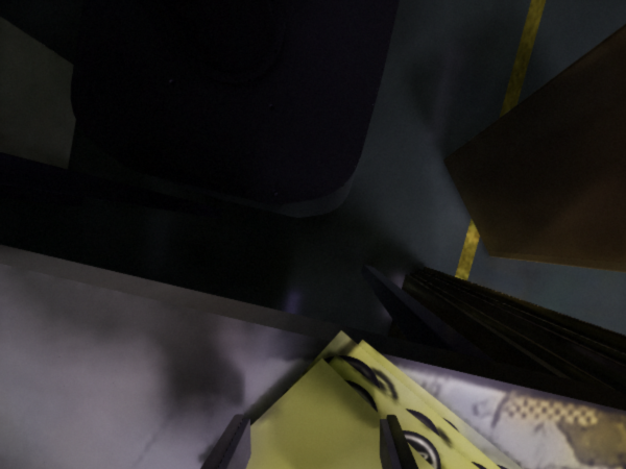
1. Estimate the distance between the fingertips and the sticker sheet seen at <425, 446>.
5.9 cm
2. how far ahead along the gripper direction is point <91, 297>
1.9 cm
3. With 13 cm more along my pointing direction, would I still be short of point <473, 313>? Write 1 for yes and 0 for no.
1
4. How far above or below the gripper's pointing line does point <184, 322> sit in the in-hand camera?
up: 4.4 cm
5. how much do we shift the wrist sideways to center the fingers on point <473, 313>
right: 24.1 cm
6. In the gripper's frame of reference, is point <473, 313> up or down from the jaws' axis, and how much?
down: 3.6 cm
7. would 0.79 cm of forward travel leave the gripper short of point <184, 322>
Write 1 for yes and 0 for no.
1
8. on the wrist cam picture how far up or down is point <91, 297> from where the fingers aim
up: 5.7 cm
